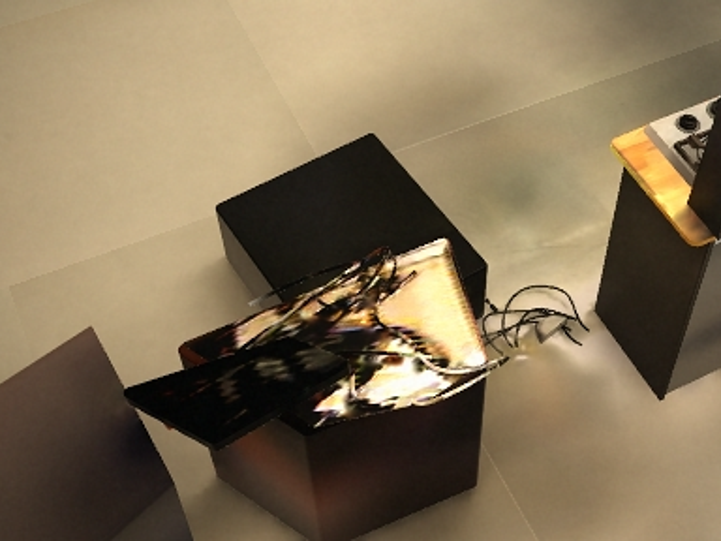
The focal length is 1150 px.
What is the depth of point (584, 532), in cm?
231.2
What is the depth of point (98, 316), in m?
2.614
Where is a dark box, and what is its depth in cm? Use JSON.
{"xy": [385, 417], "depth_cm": 197.2}
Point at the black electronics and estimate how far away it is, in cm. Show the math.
Location: (282, 374)
Endpoints: (162, 422), (348, 362)
Span in the image = √((348 - 162)² + (422 - 362)²) = 195 px
Actual span ≈ 32.0 cm
Depth = focal length × actual span / span in the image = 1150 × 32.0 / 195 = 188.7 cm
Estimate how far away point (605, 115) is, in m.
3.026
